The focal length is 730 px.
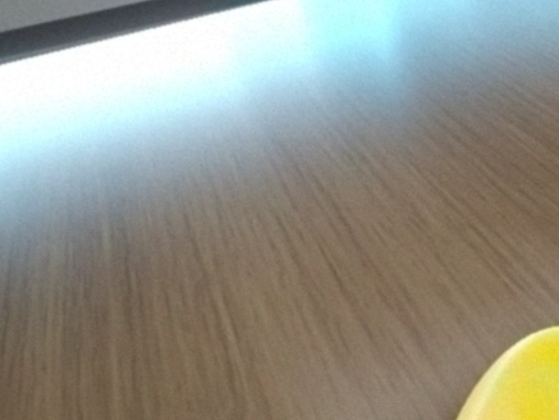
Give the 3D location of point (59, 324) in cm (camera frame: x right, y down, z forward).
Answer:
(-4.6, 2.5, 16.5)

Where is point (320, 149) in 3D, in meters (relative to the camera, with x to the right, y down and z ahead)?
(0.012, -0.017, 0.213)

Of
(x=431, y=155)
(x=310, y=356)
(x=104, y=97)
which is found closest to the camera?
(x=310, y=356)

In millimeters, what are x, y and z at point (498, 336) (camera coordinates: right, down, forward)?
(40, 23, 127)

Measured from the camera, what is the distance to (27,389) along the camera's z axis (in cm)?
14.7

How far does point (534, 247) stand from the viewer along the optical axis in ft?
0.48

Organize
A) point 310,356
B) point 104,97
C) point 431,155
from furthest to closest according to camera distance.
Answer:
1. point 104,97
2. point 431,155
3. point 310,356

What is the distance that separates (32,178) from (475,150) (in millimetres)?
134

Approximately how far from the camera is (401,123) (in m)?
0.22

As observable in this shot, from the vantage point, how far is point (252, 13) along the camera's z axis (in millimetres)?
358

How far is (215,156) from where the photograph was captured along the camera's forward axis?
8.80 inches

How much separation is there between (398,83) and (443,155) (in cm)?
5.8

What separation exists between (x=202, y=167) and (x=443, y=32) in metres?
0.12

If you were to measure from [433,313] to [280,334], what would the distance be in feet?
0.10

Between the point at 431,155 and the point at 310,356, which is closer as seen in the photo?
the point at 310,356

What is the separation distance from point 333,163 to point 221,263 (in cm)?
4.9

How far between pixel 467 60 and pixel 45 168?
0.14 meters

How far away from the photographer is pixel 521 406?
3.43 inches

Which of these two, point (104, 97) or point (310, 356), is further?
point (104, 97)

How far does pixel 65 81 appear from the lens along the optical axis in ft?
1.05

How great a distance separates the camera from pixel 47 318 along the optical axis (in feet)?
0.55

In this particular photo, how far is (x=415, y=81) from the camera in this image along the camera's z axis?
0.24m
